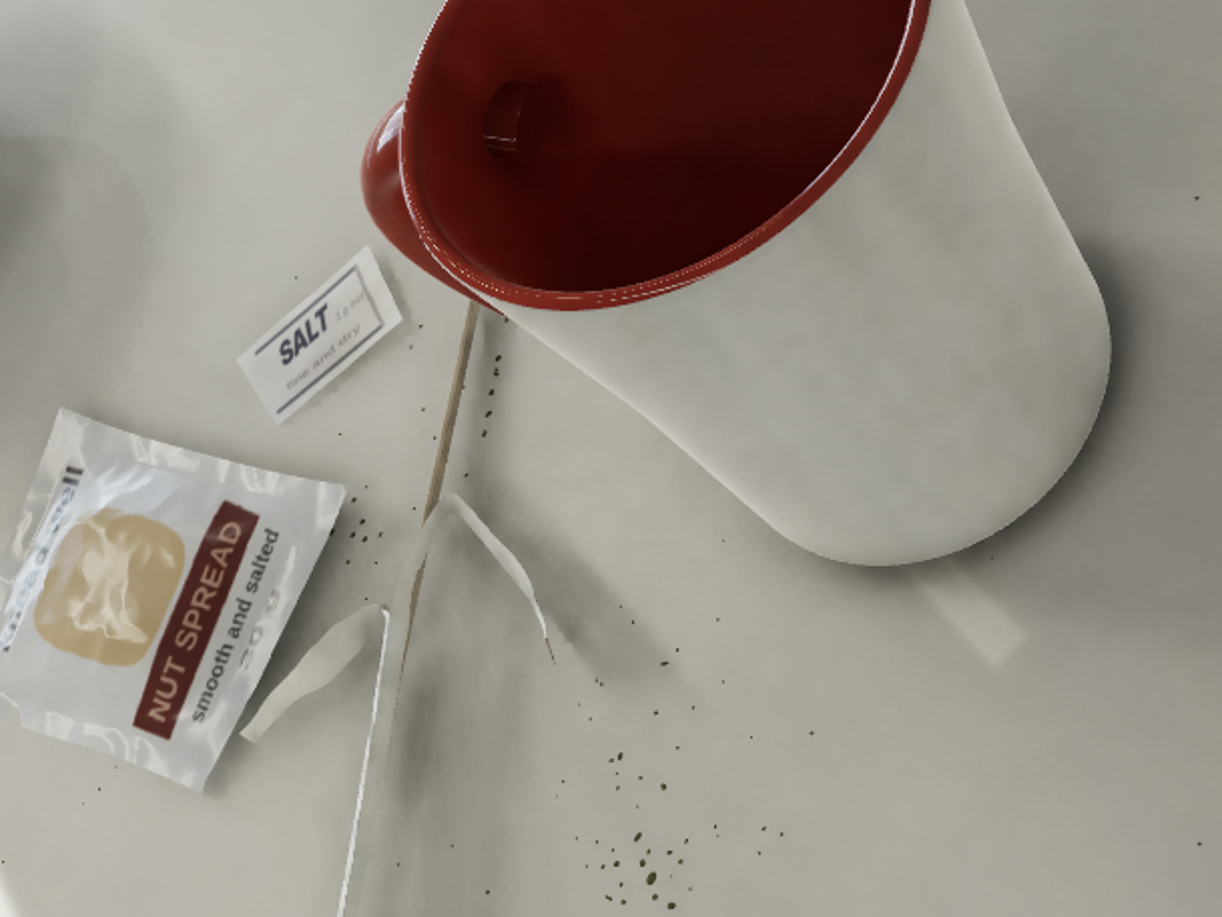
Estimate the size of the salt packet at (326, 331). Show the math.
True size ≈ 3.9 cm
Edges: (256, 392), (385, 281)
Size in the image = √((385 - 256)² + (392 - 281)²) = 170 px
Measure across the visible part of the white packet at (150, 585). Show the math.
True size ≈ 6.9 cm
Edges: (91, 748), (199, 453)
Size in the image = √((199 - 91)² + (748 - 453)²) = 314 px
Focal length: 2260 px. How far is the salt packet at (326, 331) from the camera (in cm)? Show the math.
Depth = focal length · true size / size in the image = 2260 · 3.9 / 170 = 51.8 cm
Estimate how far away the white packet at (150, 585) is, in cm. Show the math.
Depth = focal length · true size / size in the image = 2260 · 6.9 / 314 = 49.7 cm
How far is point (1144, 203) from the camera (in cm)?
41.2
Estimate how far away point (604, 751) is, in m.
0.419
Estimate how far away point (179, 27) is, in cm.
59.0
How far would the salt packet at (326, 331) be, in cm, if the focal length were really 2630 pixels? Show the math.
Depth = focal length · true size / size in the image = 2630 · 3.9 / 170 = 60.3 cm
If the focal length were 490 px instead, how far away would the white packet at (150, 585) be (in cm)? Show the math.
Depth = focal length · true size / size in the image = 490 · 6.9 / 314 = 10.8 cm
